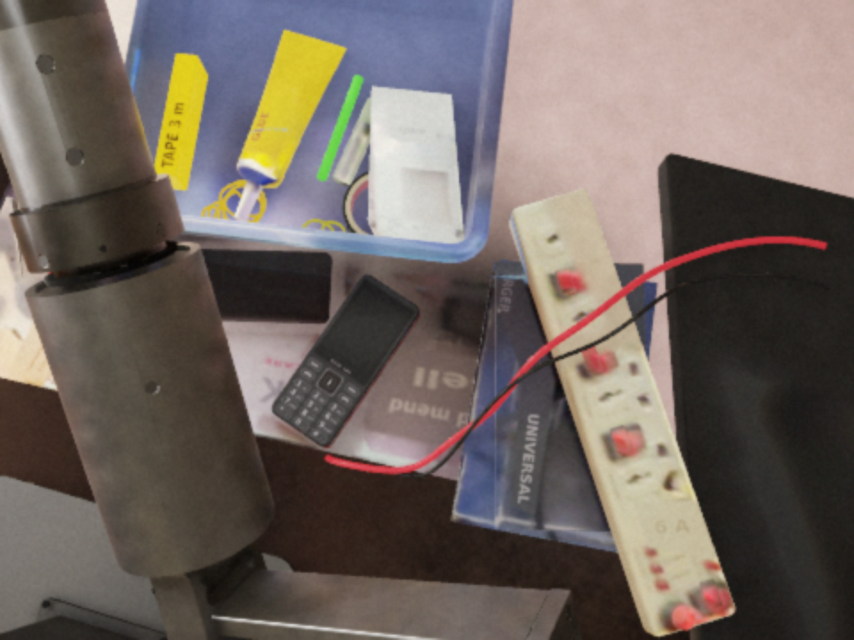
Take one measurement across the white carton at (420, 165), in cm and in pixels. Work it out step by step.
Actual span ≈ 5.9 cm
Endpoints: (370, 165), (457, 165)
Apparent span = 457 - 370 = 87 px
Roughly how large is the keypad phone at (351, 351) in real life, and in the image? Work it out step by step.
Actual span ≈ 11.2 cm
Endpoints: (298, 430), (394, 291)
Apparent span = √((394 - 298)² + (430 - 291)²) = 169 px
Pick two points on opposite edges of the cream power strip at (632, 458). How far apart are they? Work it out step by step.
Actual span ≈ 16.8 cm
Endpoints: (593, 346), (692, 627)
Apparent span = √((692 - 593)² + (627 - 346)²) = 298 px
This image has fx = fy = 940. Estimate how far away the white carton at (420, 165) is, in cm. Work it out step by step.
Depth = focal length × actual span / apparent span = 940 × 5.9 / 87 = 63.7 cm
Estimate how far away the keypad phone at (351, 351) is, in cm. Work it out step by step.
Depth = focal length × actual span / apparent span = 940 × 11.2 / 169 = 62.3 cm
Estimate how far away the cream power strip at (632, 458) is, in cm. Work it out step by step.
Depth = focal length × actual span / apparent span = 940 × 16.8 / 298 = 53.0 cm
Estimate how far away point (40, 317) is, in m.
0.301
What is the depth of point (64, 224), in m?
0.287
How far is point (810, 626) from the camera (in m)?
0.560
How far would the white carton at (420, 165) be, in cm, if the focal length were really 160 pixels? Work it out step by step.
Depth = focal length × actual span / apparent span = 160 × 5.9 / 87 = 10.9 cm
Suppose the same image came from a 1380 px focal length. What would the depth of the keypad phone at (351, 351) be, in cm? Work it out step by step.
Depth = focal length × actual span / apparent span = 1380 × 11.2 / 169 = 91.5 cm
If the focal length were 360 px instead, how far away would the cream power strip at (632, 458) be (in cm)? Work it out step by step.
Depth = focal length × actual span / apparent span = 360 × 16.8 / 298 = 20.3 cm
